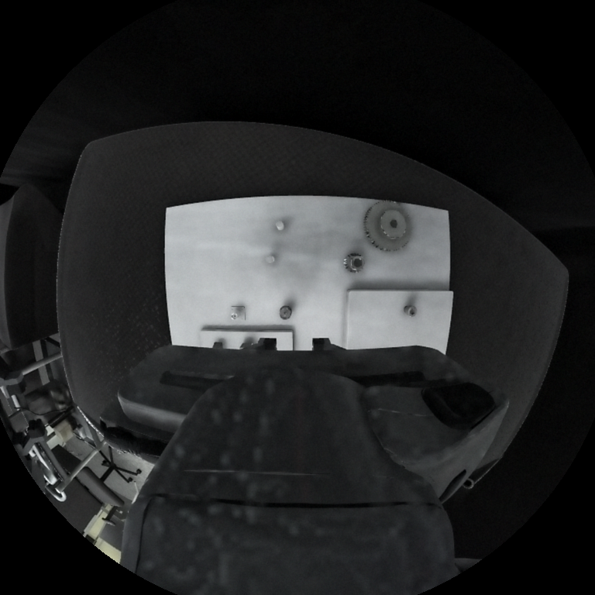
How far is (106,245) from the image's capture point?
251 mm

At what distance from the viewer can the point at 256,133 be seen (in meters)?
0.231

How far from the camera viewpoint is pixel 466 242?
0.253m

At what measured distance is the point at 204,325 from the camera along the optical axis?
0.860ft

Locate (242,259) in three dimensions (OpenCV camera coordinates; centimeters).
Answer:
(-6.5, -4.5, 25.1)

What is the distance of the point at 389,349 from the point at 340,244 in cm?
15.0

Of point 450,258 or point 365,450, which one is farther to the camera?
point 450,258

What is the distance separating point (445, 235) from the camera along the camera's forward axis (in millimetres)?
247

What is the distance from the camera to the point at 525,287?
0.264m

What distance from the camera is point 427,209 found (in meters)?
0.243

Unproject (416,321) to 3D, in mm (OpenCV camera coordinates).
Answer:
(149, 30, 249)

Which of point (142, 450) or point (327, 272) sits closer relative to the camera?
point (142, 450)

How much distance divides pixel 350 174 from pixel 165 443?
30.2 cm

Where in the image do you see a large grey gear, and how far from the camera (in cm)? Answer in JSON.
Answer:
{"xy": [380, 228], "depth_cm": 23.2}

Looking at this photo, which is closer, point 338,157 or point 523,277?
point 338,157

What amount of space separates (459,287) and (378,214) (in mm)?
169

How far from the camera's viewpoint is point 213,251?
250 millimetres

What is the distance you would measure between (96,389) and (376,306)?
0.530m
